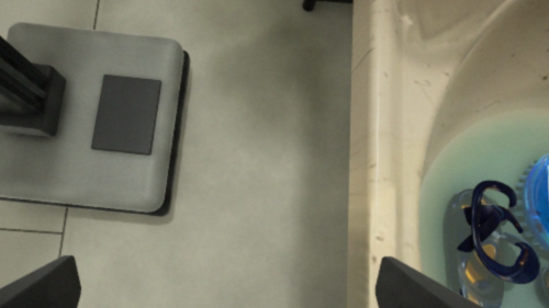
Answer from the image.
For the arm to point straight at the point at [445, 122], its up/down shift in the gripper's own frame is 5 centimetres down.
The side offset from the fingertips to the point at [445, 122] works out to 21 centimetres right.
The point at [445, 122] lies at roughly 39 centimetres from the camera.
